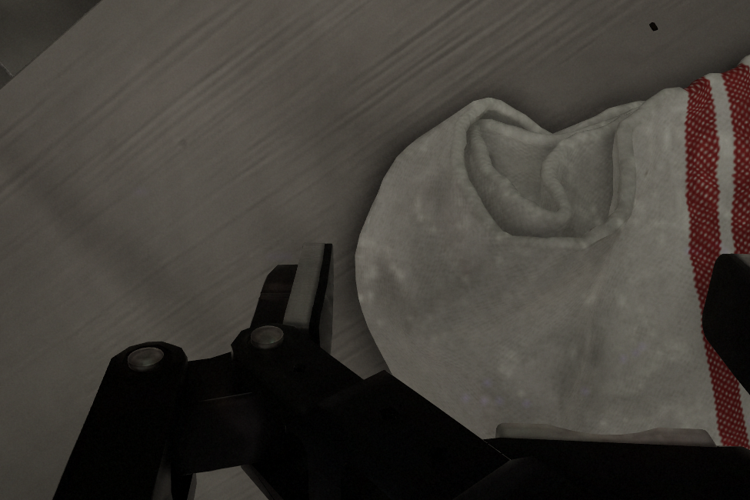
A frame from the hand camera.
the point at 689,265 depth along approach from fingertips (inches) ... 1.4
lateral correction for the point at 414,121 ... left
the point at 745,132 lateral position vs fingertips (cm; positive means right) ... 7.1
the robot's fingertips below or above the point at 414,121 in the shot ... below
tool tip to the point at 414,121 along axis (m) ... 0.057
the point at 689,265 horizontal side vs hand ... right
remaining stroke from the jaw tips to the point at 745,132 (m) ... 0.037
